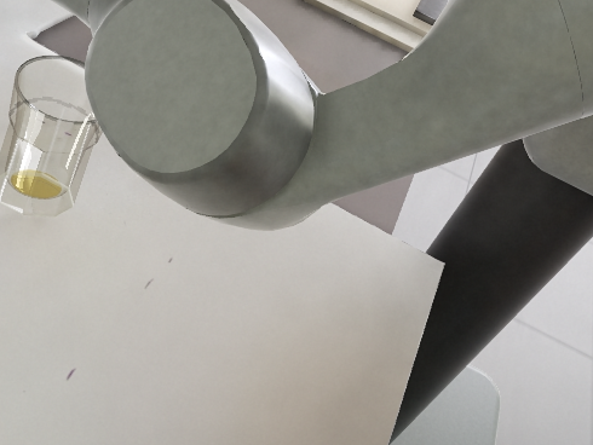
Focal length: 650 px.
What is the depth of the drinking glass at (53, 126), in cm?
55.8
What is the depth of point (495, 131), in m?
0.290
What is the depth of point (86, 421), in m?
0.447
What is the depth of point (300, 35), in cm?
88.8
